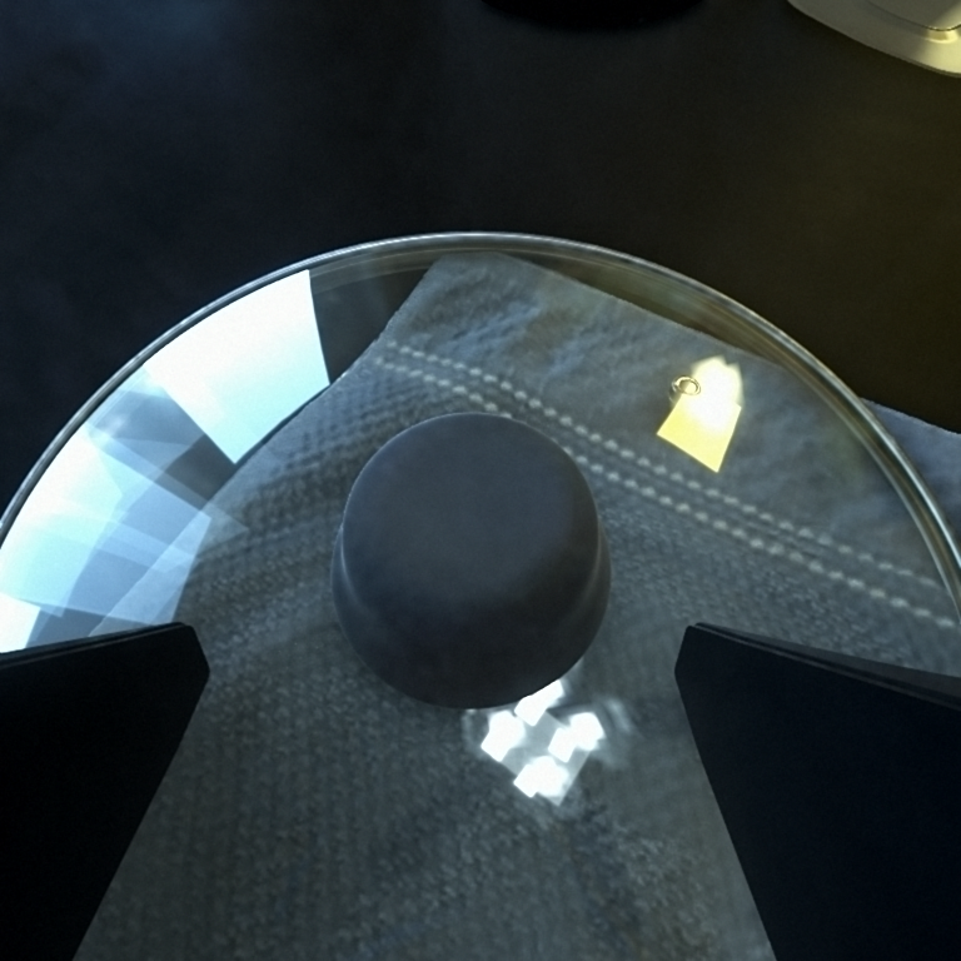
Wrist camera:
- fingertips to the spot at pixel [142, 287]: 20.5cm.
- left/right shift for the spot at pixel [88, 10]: 19.8cm to the left.
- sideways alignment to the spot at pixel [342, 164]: 5.3cm to the left.
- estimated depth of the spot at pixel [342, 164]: 26.0cm.
